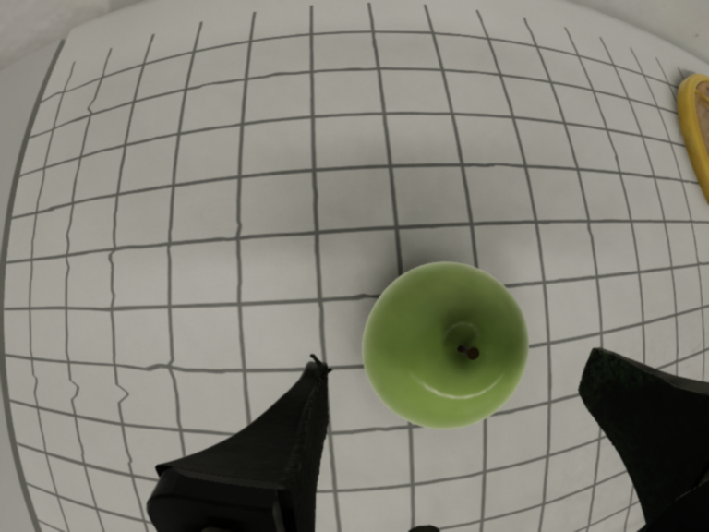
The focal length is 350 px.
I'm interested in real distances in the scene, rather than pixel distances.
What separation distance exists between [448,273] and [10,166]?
1.312ft

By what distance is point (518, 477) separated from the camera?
0.185 meters

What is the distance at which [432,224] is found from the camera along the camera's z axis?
20.7 centimetres

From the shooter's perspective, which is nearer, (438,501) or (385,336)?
(385,336)

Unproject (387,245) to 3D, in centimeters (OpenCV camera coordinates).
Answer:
(1.9, -1.2, 20.5)

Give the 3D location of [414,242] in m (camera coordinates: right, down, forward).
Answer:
(0.035, -0.014, 0.205)

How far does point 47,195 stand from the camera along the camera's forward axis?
0.673 feet

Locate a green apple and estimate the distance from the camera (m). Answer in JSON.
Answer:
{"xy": [424, 358], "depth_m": 0.125}

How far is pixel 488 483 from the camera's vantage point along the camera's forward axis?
18.5cm

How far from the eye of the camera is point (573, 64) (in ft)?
0.759

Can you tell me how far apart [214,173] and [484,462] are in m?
0.252

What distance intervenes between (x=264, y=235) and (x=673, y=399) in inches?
8.21

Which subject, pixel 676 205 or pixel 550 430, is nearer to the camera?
pixel 550 430

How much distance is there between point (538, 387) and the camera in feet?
0.638

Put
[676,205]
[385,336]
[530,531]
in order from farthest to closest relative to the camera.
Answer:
[676,205] > [530,531] > [385,336]

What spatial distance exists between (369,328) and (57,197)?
261 millimetres

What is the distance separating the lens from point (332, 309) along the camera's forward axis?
0.652ft

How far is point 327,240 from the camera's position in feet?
0.670
